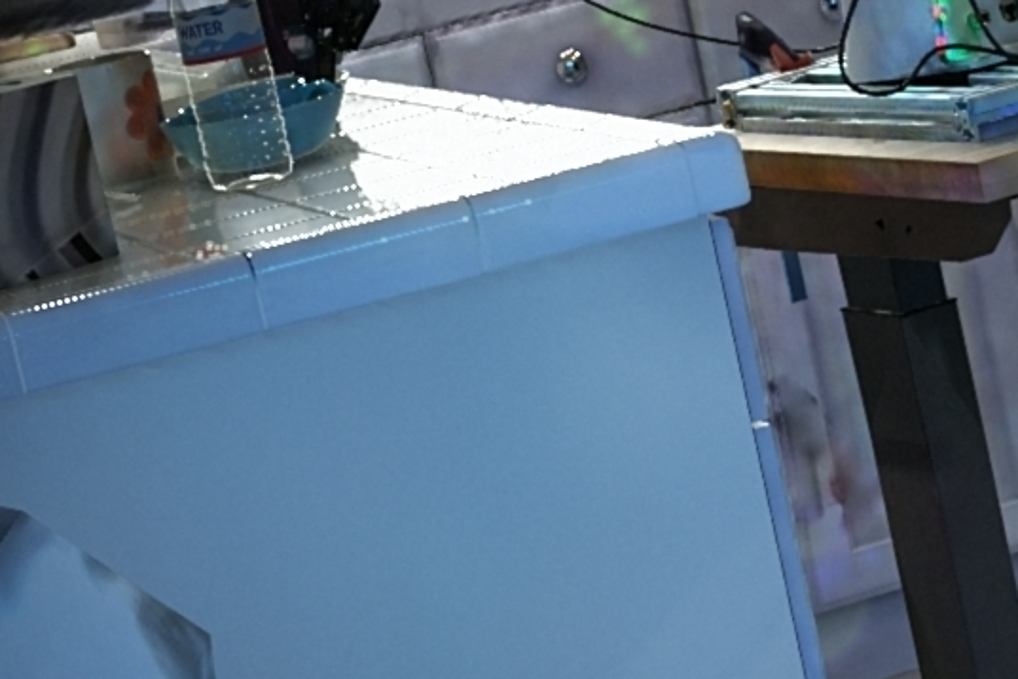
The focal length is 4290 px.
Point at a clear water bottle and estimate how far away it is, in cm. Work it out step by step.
Position in the image: (253, 141)
Opposite edges: (185, 73), (269, 55)
Span in pixels = √((269 − 185)² + (73 − 55)²) = 86 px
Physical span ≈ 6.2 cm
Depth = focal length × physical span / span in pixels = 4290 × 6.2 / 86 = 309.3 cm
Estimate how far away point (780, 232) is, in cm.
375.6
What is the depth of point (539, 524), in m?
2.930
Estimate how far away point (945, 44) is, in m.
3.593
